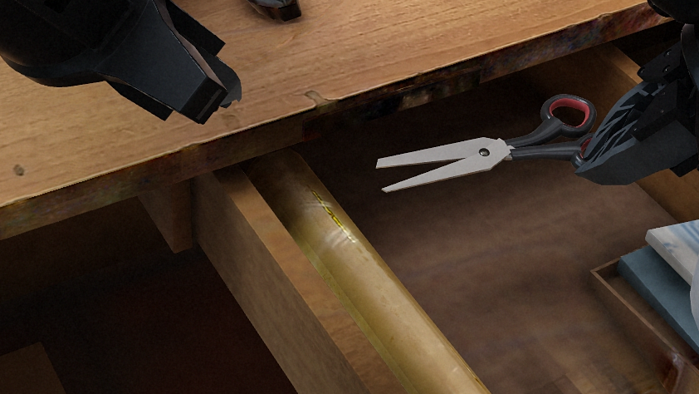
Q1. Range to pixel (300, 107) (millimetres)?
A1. 710

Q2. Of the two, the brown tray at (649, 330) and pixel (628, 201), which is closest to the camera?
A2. brown tray at (649, 330)

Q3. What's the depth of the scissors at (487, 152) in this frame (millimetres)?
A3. 703

